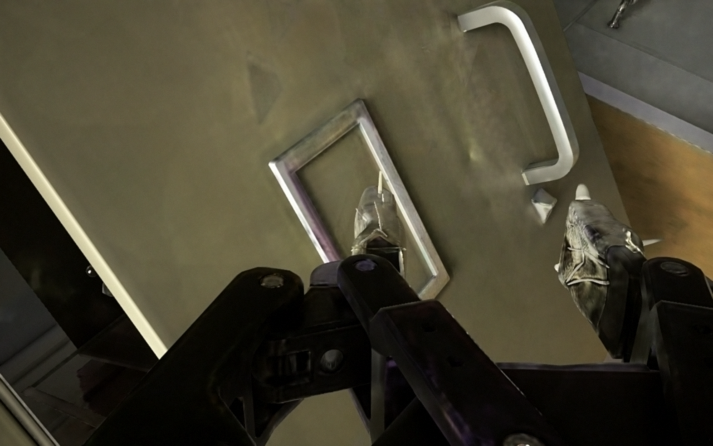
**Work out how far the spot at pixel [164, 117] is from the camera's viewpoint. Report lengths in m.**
0.185

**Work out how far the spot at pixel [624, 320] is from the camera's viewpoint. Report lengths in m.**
0.131

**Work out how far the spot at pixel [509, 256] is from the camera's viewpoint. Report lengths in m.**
0.308

